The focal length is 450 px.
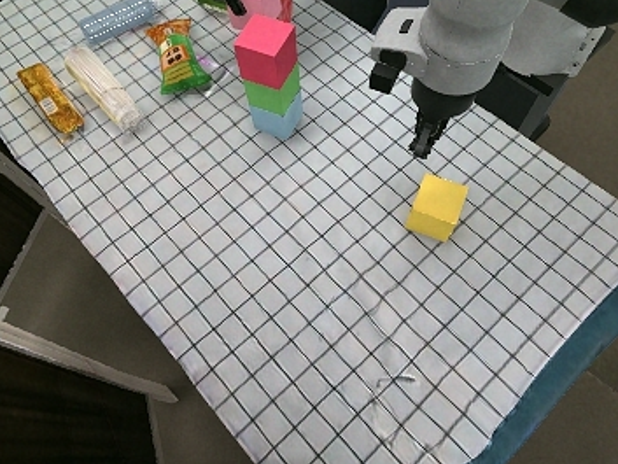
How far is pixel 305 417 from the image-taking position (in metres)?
0.643

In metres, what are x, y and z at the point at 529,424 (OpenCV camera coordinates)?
(0.303, 0.264, 0.625)

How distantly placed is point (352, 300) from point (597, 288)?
375mm

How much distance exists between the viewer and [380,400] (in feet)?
2.107

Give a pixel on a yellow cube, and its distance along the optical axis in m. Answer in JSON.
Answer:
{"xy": [431, 205], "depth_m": 0.696}

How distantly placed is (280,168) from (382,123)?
0.213m

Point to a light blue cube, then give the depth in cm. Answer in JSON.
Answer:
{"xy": [284, 123], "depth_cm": 79.8}

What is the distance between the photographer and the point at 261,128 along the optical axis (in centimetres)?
84.7

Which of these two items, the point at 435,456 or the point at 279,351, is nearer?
the point at 435,456

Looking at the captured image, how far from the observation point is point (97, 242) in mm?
774

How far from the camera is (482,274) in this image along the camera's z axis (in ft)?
2.352

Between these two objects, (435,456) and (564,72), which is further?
(564,72)

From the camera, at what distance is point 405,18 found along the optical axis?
483 mm

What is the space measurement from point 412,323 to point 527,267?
0.680ft

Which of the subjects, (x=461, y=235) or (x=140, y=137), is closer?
(x=461, y=235)

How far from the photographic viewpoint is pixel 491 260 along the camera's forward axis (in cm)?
72.6

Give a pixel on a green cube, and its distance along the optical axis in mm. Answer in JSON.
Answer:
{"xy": [256, 98], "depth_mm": 771}

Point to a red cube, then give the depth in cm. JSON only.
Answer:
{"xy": [254, 53], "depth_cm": 66.7}

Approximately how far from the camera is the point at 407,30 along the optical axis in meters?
0.470

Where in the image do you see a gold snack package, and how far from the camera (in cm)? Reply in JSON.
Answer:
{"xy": [44, 97], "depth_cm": 85.7}

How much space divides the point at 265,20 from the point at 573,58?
1.949ft

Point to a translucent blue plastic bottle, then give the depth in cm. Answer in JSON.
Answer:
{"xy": [118, 21], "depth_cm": 94.8}

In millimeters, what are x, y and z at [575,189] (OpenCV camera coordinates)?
(451, -72, 772)
